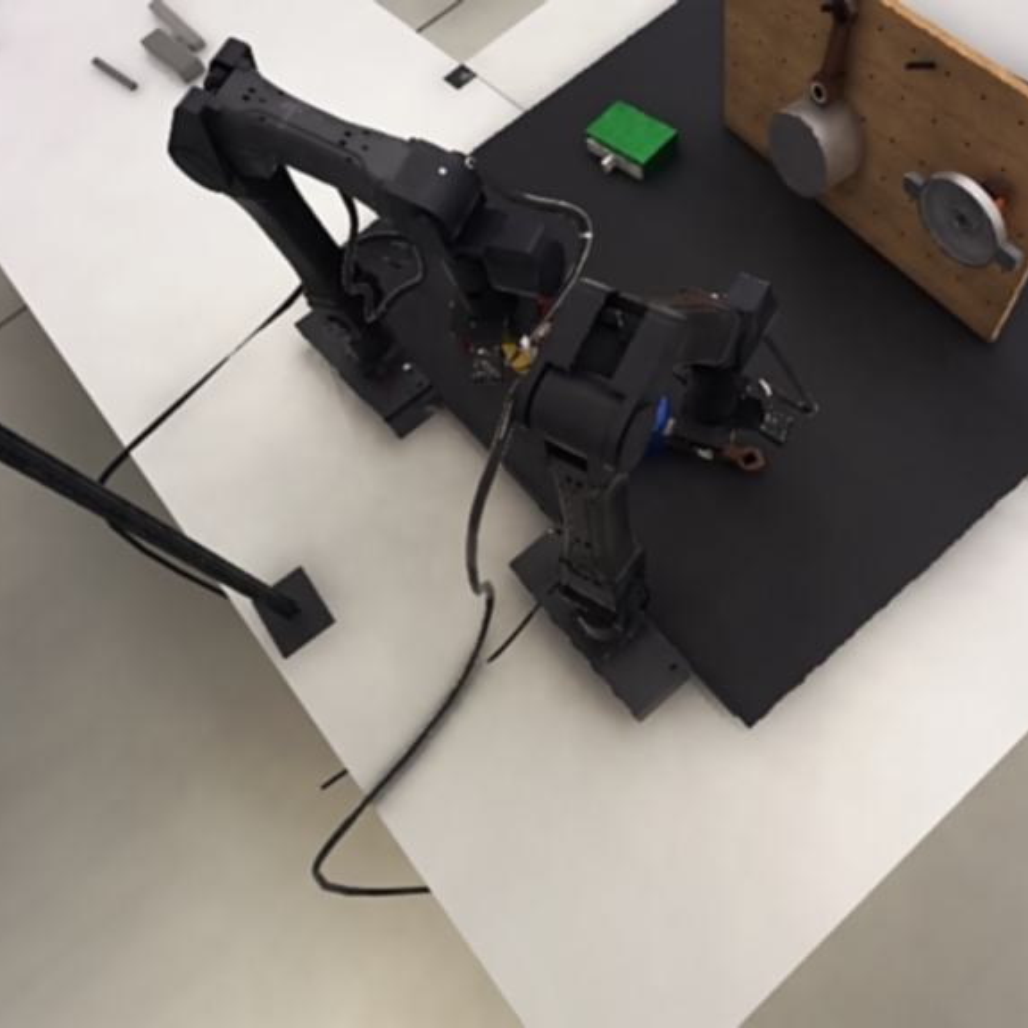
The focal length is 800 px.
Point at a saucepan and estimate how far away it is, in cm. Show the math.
Position in the image: (796, 152)
Endpoints: (776, 168), (854, 116)
Apparent size = √((854 - 776)² + (168 - 116)²) = 94 px
Actual size ≈ 12.6 cm
Distance from the camera = focal length · actual size / apparent size = 800 · 12.6 / 94 = 107.2 cm
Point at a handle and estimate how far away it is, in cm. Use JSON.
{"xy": [836, 84], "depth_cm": 97.7}
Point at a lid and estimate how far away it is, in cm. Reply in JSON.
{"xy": [982, 213], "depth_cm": 86.3}
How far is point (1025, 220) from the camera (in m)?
0.88
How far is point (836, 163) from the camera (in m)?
1.02
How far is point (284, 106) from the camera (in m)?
0.73
